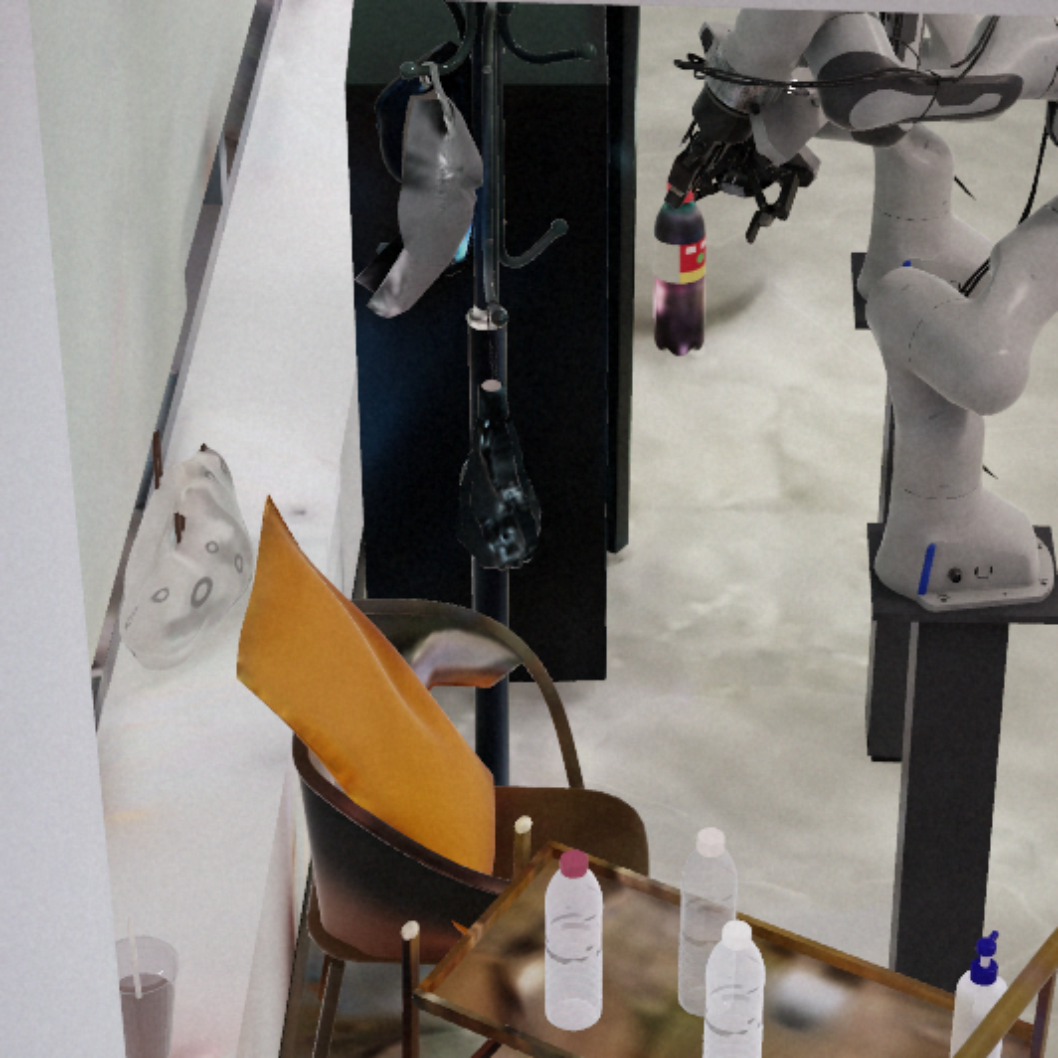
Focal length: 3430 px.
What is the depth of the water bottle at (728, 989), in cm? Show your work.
Real span ≈ 6.0 cm
Endpoints: (706, 988), (763, 991)
Apparent span = √((763 − 706)² + (991 − 988)²) = 57 px
Distance = focal length × real span / apparent span = 3430 × 6.0 / 57 = 361.1 cm
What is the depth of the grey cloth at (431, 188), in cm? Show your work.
Real span ≈ 26.9 cm
Endpoints: (393, 316), (456, 107)
Apparent span = √((456 − 393)² + (316 − 107)²) = 218 px
Distance = focal length × real span / apparent span = 3430 × 26.9 / 218 = 423.2 cm
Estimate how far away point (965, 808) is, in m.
4.441
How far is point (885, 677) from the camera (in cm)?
519.4
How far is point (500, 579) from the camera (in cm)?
464.0
